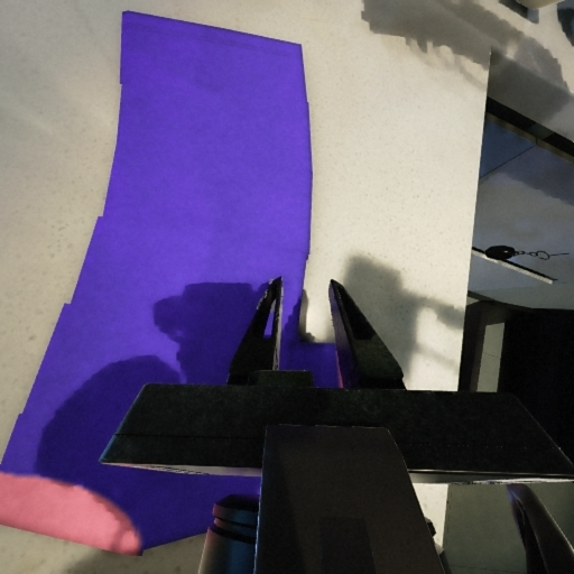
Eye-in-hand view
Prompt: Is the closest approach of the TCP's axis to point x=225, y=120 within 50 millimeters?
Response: no

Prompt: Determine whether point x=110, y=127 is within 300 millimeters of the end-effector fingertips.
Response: yes

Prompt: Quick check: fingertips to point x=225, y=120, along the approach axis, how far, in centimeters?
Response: Roughly 11.5 centimeters.

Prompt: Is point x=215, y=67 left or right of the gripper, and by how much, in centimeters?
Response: Just about 8.2 centimeters to the left.

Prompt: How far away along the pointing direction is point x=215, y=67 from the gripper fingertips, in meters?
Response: Approx. 0.153 meters.

